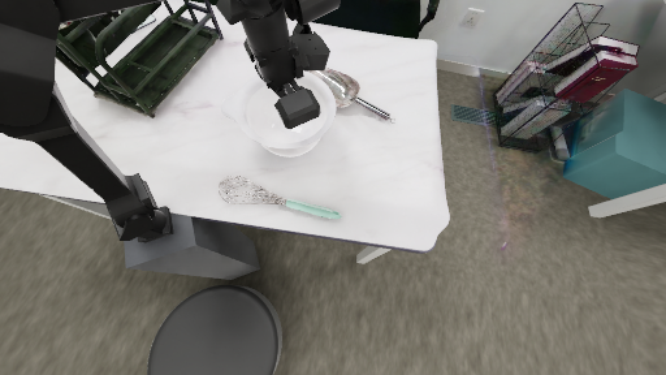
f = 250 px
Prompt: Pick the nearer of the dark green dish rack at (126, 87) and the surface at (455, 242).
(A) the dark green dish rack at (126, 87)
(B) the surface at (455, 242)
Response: A

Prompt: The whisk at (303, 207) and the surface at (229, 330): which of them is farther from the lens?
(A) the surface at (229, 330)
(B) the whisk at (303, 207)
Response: A

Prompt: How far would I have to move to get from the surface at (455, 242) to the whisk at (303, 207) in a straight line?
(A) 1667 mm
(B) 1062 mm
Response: B

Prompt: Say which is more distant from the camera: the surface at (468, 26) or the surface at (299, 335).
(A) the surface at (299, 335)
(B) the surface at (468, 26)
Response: B

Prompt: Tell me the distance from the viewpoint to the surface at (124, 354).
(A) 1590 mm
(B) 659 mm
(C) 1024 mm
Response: C

